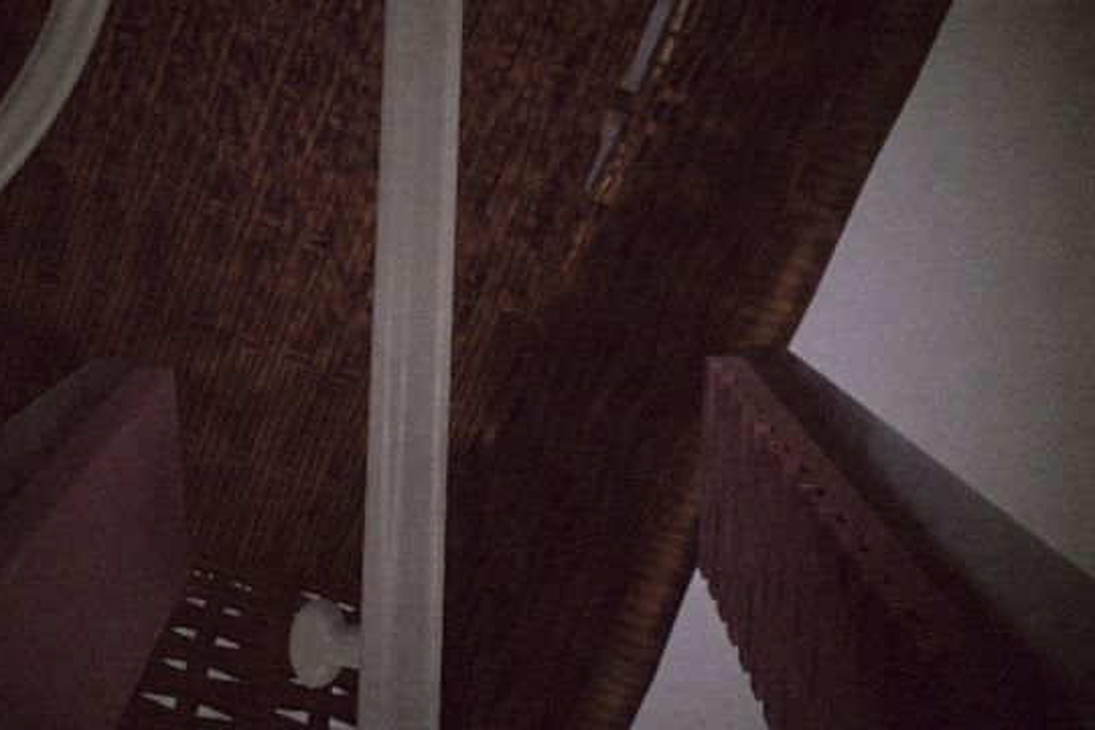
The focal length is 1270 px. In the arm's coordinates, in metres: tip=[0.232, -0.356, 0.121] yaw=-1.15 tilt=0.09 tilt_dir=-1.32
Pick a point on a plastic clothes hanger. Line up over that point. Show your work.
Plastic clothes hanger: at (402, 394)
Going straight down, the gripper lands at: (413, 335)
Offset right in the image ≈ -0.001 m
Offset up in the image ≈ -0.007 m
Image right, in the arm's axes = (cos(yaw), sin(yaw)) = (cos(-1.15), sin(-1.15)) = (0.408, -0.913)
Image up, in the arm's axes = (-sin(yaw), cos(yaw)) = (0.913, 0.408)
Move = offset right × image right + offset up × image up = -0.001 × (0.408, -0.913) + (-0.007) × (0.913, 0.408) = (-0.007, -0.002) m
New position = tip + move = (0.232, -0.356) + (-0.007, -0.002) = (0.225, -0.358) m
Distance to move = √((-0.007)² + (-0.002)²) = 0.007 m
Lined up before moving (within 0.02 m)? 0.007 < 0.02, so yes
